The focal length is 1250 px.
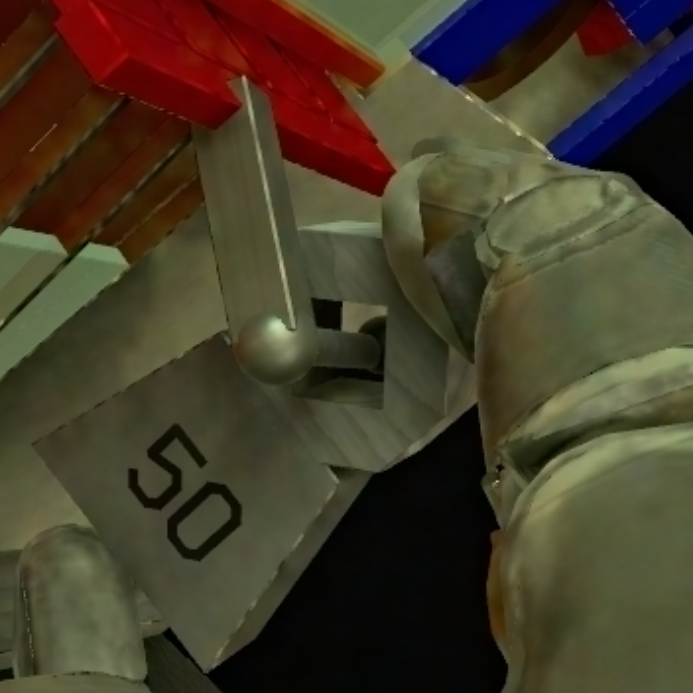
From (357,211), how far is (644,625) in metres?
0.15

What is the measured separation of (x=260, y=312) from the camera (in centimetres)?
12.2

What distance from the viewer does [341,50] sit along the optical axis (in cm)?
16.3

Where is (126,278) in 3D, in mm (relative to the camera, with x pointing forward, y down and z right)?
(180, -9, -31)

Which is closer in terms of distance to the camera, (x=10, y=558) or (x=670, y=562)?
(x=670, y=562)

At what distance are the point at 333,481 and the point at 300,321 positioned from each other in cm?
2.5

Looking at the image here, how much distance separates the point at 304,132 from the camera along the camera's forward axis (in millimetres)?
138

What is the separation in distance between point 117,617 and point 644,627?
0.342 feet

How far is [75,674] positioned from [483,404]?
39 millimetres

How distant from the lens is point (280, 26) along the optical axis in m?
0.15

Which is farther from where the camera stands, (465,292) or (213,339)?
(213,339)

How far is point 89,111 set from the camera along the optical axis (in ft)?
0.48

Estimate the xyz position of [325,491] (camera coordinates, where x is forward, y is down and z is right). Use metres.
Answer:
(0.140, 0.016, -0.002)

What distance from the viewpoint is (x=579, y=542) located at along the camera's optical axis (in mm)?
68

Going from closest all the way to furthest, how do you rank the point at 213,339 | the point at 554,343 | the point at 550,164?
the point at 554,343 < the point at 550,164 < the point at 213,339

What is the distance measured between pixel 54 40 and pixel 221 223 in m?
0.03

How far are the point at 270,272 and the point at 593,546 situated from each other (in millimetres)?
61

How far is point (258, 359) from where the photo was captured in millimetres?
121

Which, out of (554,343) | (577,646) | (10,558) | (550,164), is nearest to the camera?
(577,646)

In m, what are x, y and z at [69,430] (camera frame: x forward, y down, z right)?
(0.155, 0.010, -0.034)

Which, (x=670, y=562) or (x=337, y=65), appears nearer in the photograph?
(x=670, y=562)

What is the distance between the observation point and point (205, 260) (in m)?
0.19

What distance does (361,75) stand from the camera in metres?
0.17
